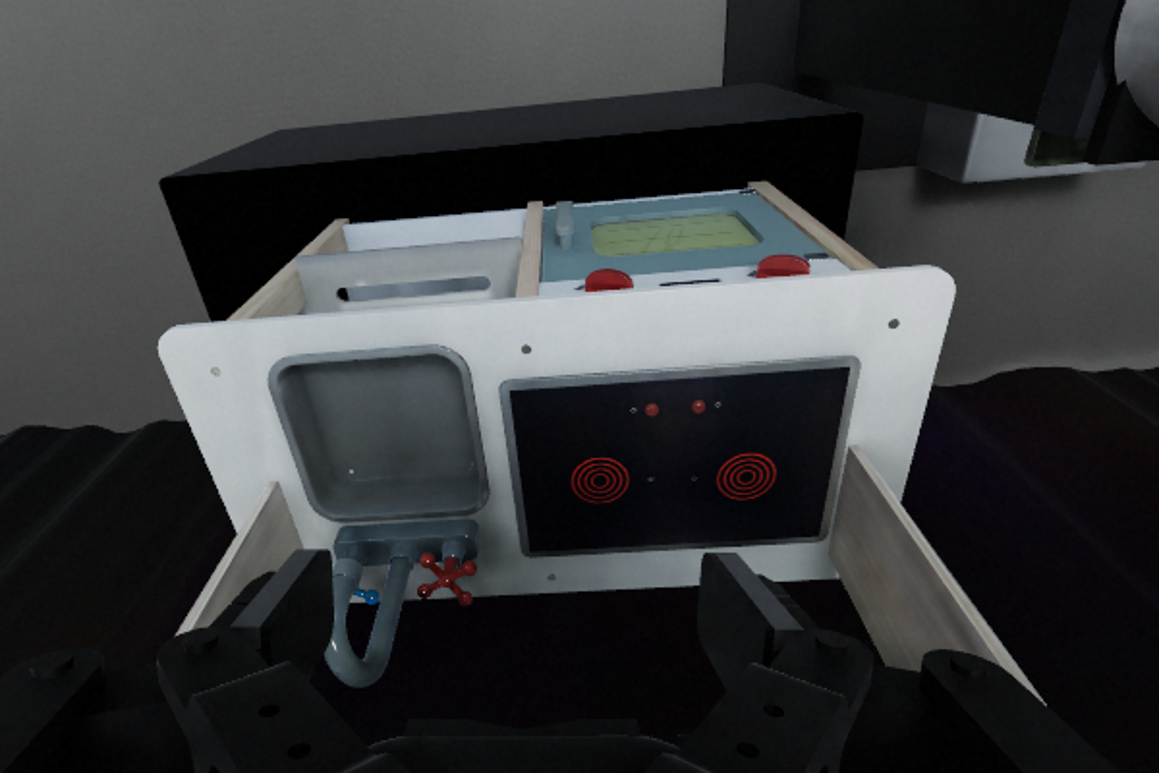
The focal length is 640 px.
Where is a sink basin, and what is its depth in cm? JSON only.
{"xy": [352, 412], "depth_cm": 59.4}
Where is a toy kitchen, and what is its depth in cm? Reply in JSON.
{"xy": [715, 321], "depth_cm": 48.1}
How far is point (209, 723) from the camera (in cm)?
7.5
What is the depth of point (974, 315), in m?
1.32
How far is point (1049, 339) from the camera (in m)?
1.34
